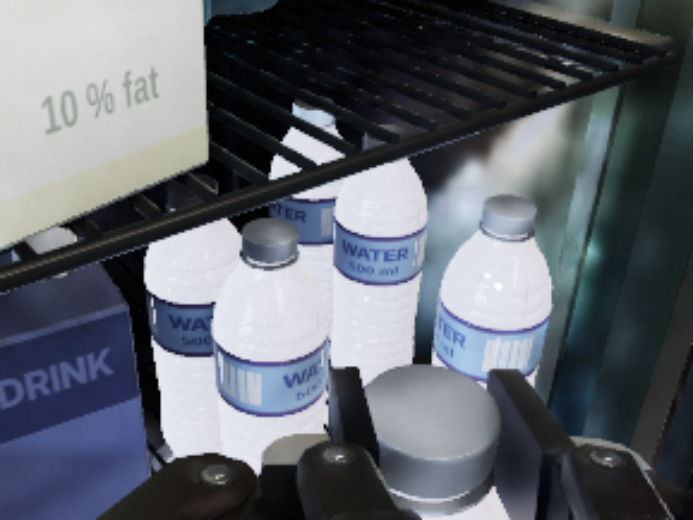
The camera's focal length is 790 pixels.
Question: what is distance of the surface at (519, 442) to the camera
Use m. A rough figure will do. Return JSON.
Answer: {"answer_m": 0.14}

Question: depth check: the surface at (29, 468) vs the surface at (547, 224), which is farther
Return JSON.
Answer: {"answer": "surface at (547, 224)"}

Question: Depth of the surface at (305, 49) from the viewer in m? A rough figure will do. Return JSON.
Answer: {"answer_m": 0.34}

Question: What's the camera's distance to the surface at (61, 420) in m? A rough figure will do. Return JSON.
Answer: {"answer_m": 0.31}

Question: Tell me the distance from the viewpoint to the surface at (248, 56). Use m. A rough figure will do. Return JSON.
Answer: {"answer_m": 0.69}

Question: What's the depth of the surface at (538, 3) in this frame in m? A rough figure will do. Return JSON.
Answer: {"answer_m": 0.44}

